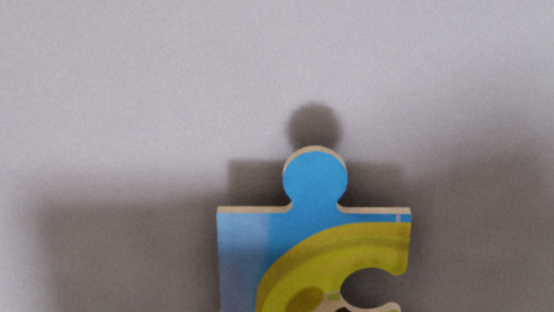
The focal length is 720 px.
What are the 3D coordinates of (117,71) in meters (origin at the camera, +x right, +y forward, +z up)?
(-0.026, 0.117, 0.014)

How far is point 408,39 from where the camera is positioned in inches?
4.49

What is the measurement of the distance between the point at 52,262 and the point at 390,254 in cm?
6.3

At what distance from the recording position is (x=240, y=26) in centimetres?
11.3

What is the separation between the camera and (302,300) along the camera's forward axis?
0.379 feet

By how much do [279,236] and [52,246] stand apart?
0.047 metres

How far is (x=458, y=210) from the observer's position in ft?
0.419

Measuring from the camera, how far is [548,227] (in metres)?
0.129

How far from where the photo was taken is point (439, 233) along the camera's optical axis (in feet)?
0.426

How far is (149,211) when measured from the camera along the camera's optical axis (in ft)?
0.422

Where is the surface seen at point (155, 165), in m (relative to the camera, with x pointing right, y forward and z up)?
(-0.021, 0.125, -0.002)

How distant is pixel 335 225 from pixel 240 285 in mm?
19

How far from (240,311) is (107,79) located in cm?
4.3

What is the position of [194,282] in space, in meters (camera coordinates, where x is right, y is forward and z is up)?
(-0.015, 0.135, -0.024)

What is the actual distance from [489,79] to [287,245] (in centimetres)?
4.3

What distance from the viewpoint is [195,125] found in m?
0.121

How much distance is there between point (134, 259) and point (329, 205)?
44 mm

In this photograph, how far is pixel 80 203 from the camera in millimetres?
128
